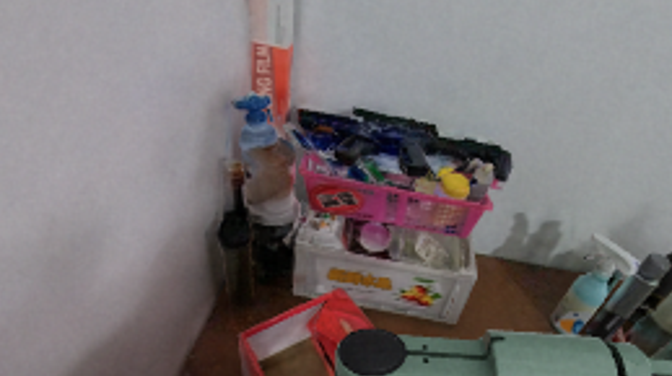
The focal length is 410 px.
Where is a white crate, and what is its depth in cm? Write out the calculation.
Position in the image: (364, 283)
Edges: (293, 271), (476, 279)
Size in the image = √((476 − 293)² + (279 − 271)²) = 183 px
True size ≈ 35.3 cm
Depth = focal length × true size / size in the image = 410 × 35.3 / 183 = 79.1 cm
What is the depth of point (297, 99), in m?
0.855
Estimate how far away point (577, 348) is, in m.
0.335
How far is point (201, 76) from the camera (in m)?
0.603
